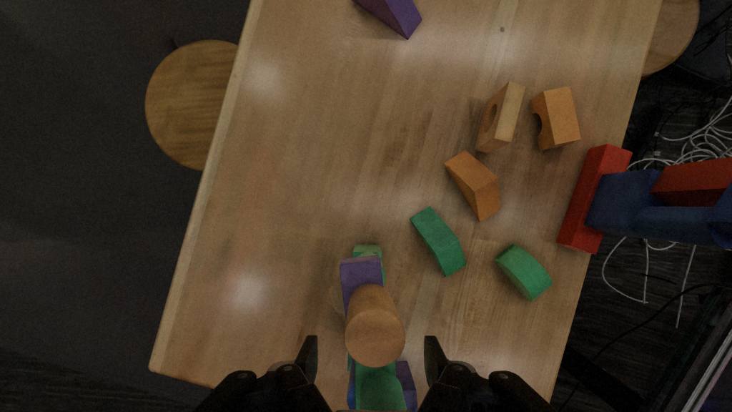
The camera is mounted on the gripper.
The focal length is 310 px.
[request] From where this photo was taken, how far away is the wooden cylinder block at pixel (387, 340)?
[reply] about 199 mm
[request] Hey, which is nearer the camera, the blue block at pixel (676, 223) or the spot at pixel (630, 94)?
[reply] the blue block at pixel (676, 223)
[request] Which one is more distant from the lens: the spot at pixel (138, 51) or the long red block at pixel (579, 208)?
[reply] the spot at pixel (138, 51)
